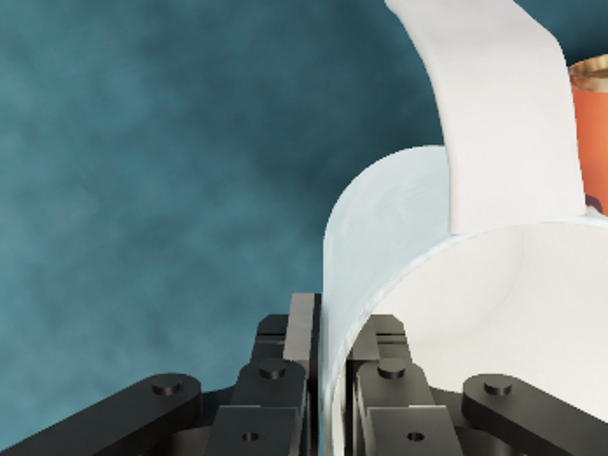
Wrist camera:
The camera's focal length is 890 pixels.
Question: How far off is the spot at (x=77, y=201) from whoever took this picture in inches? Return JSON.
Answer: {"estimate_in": 12}

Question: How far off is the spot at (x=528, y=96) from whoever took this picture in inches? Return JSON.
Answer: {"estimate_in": 6}

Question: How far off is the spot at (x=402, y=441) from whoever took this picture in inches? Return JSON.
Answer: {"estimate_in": 5}

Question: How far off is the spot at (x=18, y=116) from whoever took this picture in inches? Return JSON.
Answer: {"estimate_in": 12}

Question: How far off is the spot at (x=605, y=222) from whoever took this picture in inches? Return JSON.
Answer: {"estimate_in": 6}

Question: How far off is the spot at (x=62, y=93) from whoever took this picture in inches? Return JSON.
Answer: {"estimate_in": 12}

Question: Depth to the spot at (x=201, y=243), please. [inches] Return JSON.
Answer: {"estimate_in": 12}

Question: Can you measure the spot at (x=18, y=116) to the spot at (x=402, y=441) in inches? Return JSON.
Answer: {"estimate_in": 8}

